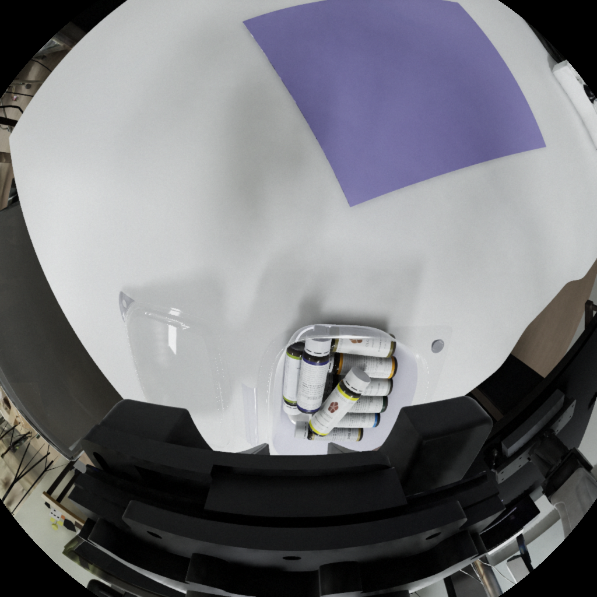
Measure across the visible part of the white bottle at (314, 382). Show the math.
True size ≈ 2.3 cm
Opposite edges: (299, 381), (325, 384)
Apparent size = √((325 − 299)² + (384 − 381)²) = 26 px
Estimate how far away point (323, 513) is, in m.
0.025
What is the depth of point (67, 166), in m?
0.186
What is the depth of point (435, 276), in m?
0.225
